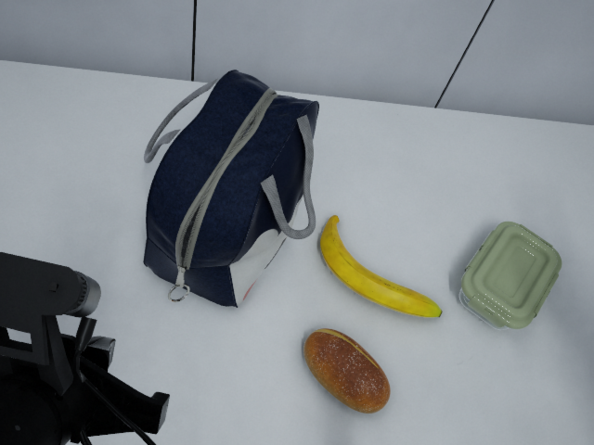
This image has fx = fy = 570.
What's the z-distance of the brown bread seen at (333, 368) from the camera in cm? Return JSON.
Answer:
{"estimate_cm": 66.0}
What's the z-distance of the yellow banana seen at (412, 301) from the camera in cm? Return JSON.
Answer:
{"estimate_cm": 74.0}
Depth estimate for point (237, 405), please. (in cm) Return JSON.
Answer:
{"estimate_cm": 66.0}
Which object, the dark blue lunch bag seen at (243, 220) or point (36, 51), has more distance to the camera? Return JSON.
Answer:
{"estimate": "point (36, 51)"}
How far is point (107, 197) from me, looking through this camera in cm? Return JSON.
Answer:
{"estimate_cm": 77.9}
Say how far the yellow banana seen at (412, 301) is from the brown bread seen at (333, 368). (in cm) Return JSON.
Answer:
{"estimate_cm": 14.9}
What is the depth value of point (574, 242) in cm? Return JSON.
Answer:
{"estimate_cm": 88.4}
